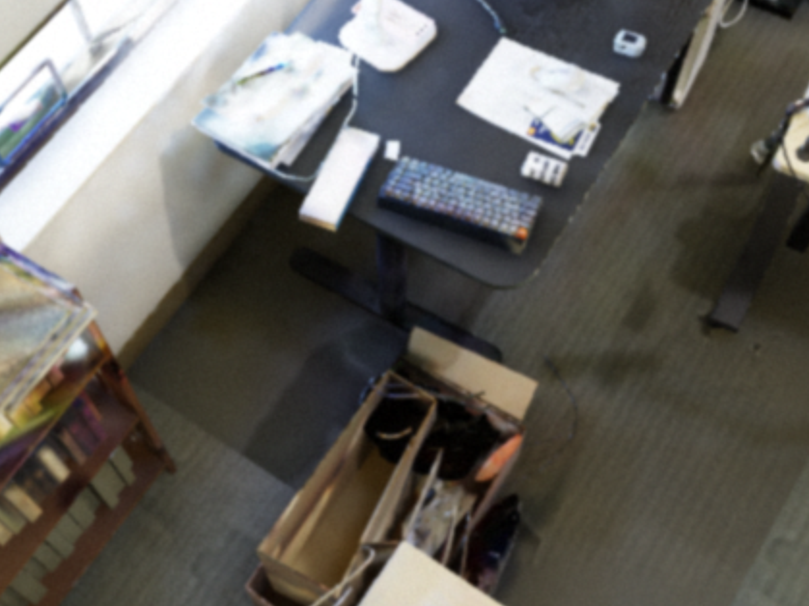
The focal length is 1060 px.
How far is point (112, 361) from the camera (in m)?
2.18
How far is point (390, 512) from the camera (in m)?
2.47
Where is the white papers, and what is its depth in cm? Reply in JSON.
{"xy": [483, 87], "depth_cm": 233.0}
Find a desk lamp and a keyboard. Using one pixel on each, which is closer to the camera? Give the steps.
Desk lamp: at (392, 53), depth ~ 239.2 cm
Keyboard: at (462, 213), depth ~ 213.5 cm
Comparison: 213.5 < 239.2
Closer: keyboard
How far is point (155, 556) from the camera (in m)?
2.66
